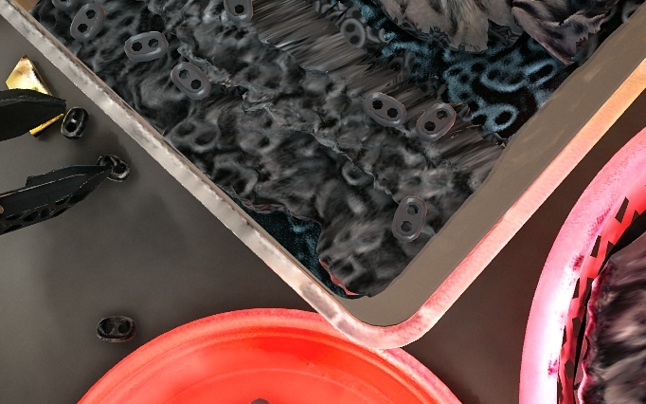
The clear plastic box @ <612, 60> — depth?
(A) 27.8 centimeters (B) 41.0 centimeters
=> (A)
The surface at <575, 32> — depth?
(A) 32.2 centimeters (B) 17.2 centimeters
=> (A)
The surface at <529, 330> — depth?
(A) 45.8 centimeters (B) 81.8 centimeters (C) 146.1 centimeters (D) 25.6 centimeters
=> (D)
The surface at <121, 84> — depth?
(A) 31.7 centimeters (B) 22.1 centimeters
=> (A)
